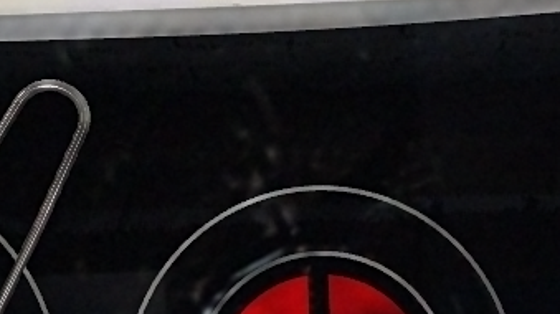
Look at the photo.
pixel (506, 261) distance from viewpoint (m) = 0.218
pixel (313, 177) distance from viewpoint (m) = 0.222
pixel (301, 116) distance from viewpoint (m) = 0.224
pixel (189, 182) distance from viewpoint (m) = 0.223
pixel (202, 161) distance from viewpoint (m) = 0.224
